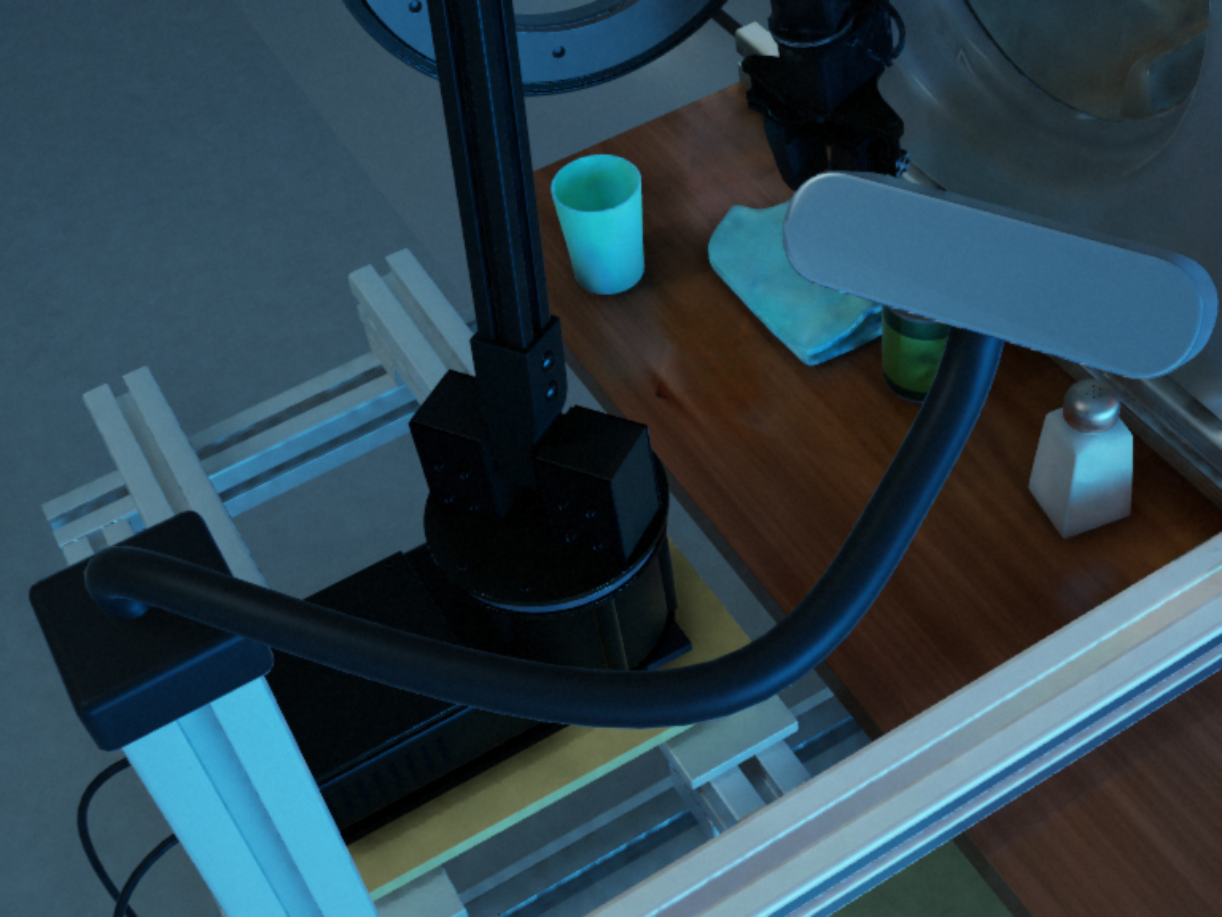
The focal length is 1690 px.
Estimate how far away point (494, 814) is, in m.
0.678
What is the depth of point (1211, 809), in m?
0.702
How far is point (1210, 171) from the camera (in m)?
0.710
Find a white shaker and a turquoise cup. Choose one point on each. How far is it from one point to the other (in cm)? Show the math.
White shaker: at (1071, 437), depth: about 76.7 cm
Turquoise cup: at (584, 196), depth: about 94.6 cm
Offset in the image plane: about 26.2 cm
Depth offset = 94.6 - 76.7 = 17.9 cm
Distance = sqrt(offset in the image plane^2 + depth offset^2) = sqrt(26.2^2 + 17.9^2) = 31.7 cm
